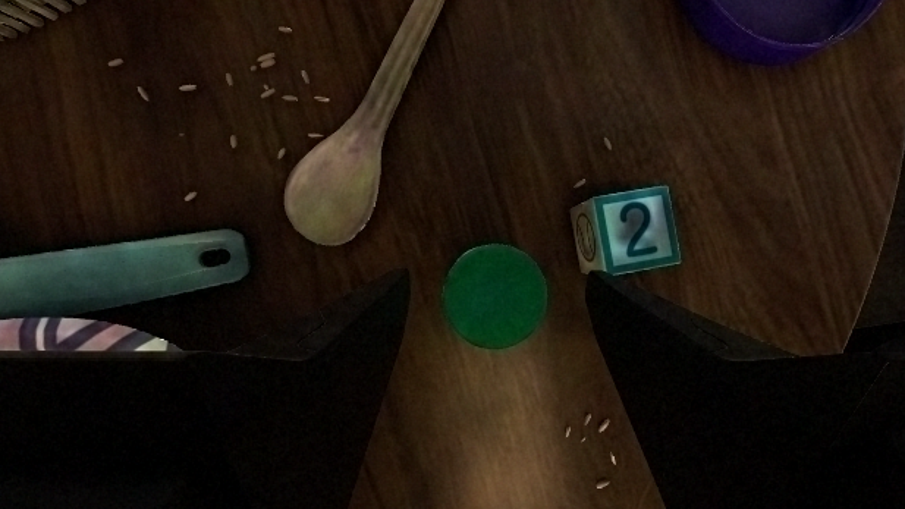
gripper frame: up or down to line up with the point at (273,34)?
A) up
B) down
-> A
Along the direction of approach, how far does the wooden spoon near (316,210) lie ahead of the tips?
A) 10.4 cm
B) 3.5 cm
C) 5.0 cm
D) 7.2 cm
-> C
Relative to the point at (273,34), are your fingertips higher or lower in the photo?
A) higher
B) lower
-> B
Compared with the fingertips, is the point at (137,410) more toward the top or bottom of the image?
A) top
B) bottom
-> B
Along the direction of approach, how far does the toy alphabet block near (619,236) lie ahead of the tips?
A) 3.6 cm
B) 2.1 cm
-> B
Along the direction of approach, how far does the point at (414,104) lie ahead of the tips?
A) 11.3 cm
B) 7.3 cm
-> B
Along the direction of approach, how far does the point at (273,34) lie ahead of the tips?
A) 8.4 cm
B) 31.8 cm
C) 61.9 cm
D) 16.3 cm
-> A
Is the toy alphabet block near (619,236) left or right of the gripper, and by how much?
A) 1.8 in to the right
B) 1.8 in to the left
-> A
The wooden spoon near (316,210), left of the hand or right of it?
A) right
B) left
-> B
